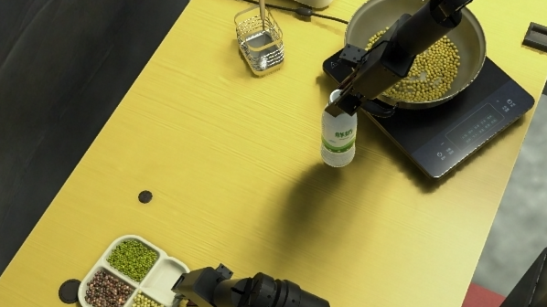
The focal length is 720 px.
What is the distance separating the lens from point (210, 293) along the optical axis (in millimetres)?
1046

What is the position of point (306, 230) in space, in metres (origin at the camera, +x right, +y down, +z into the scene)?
(0.062, 0.142, 1.322)

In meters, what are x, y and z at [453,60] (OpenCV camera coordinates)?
(0.356, -0.184, 1.409)

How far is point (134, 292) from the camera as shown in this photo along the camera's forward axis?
1268 millimetres

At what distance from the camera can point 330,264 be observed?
1.288m

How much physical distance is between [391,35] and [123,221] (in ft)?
2.118

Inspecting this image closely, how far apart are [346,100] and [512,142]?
462 mm

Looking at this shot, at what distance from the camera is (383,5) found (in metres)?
1.422

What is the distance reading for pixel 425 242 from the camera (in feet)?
4.252

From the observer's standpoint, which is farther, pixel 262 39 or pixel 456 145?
pixel 262 39

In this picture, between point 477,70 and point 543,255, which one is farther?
point 477,70

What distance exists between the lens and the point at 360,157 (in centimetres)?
138.6

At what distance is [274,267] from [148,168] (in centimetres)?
32.0

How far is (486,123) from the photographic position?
134.7cm

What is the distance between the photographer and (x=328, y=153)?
128.4cm

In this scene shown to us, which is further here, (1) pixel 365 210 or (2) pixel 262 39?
(2) pixel 262 39

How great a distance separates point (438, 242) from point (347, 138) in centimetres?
26.5
